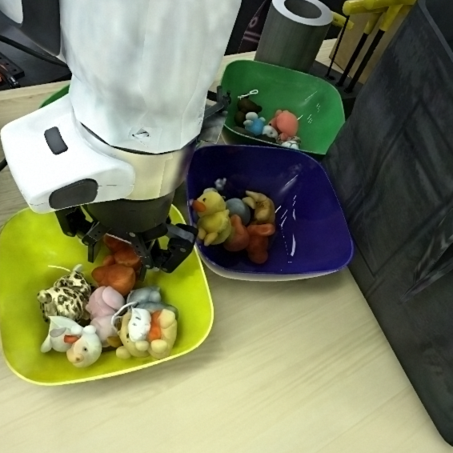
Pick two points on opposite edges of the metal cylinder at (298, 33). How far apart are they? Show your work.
Real size ≈ 9.7 cm
Opposite edges: (265, 23), (323, 41)
Apparent size = √((323 − 265)² + (41 − 23)²) = 61 px
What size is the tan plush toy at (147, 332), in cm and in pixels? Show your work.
Real size ≈ 6.1 cm
Opposite edges: (117, 332), (176, 332)
Apparent size = 176 − 117 = 59 px
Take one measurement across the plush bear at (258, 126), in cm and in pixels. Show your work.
Real size ≈ 6.1 cm
Opposite edges: (245, 117), (276, 138)
Apparent size = √((276 − 245)² + (138 − 117)²) = 37 px
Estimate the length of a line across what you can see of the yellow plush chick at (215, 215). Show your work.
Real size ≈ 4.1 cm
Opposite edges: (197, 221), (228, 212)
Apparent size = √((228 − 197)² + (221 − 212)²) = 32 px
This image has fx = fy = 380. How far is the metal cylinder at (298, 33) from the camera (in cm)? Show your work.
Distance = focal length × real size ÷ apparent size = 380 × 9.7 ÷ 61 = 60.4 cm
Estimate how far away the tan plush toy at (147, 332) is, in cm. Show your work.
Distance = focal length × real size ÷ apparent size = 380 × 6.1 ÷ 59 = 39.3 cm
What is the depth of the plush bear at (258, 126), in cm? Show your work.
Distance = focal length × real size ÷ apparent size = 380 × 6.1 ÷ 37 = 62.6 cm
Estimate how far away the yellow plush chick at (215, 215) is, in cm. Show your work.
Distance = focal length × real size ÷ apparent size = 380 × 4.1 ÷ 32 = 48.7 cm
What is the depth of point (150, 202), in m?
0.29
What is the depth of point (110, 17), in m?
0.17
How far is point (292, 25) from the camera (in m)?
0.58
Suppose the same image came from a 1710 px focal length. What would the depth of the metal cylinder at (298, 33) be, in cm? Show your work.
Distance = focal length × real size ÷ apparent size = 1710 × 9.7 ÷ 61 = 271.9 cm
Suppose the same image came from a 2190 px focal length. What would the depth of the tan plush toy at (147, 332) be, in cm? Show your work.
Distance = focal length × real size ÷ apparent size = 2190 × 6.1 ÷ 59 = 226.4 cm
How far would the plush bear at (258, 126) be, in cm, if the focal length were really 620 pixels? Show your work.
Distance = focal length × real size ÷ apparent size = 620 × 6.1 ÷ 37 = 102.2 cm
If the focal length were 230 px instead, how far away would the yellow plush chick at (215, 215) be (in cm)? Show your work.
Distance = focal length × real size ÷ apparent size = 230 × 4.1 ÷ 32 = 29.5 cm
